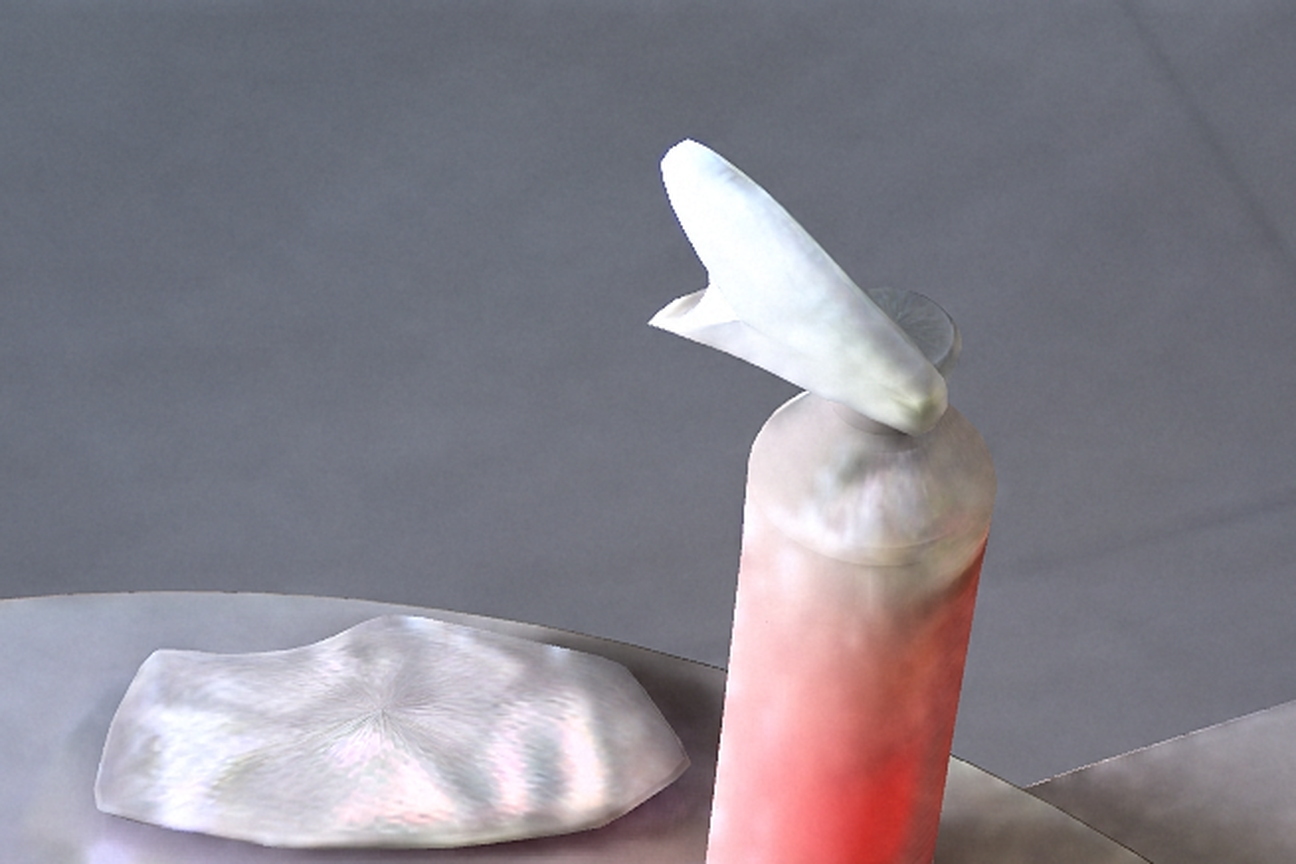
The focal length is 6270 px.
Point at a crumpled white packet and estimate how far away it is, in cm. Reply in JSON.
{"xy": [394, 736], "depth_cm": 146.7}
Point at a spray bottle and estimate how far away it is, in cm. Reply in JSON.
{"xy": [843, 831], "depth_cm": 140.2}
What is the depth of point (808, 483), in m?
1.34
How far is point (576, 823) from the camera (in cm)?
146.0
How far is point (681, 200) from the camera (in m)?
1.33
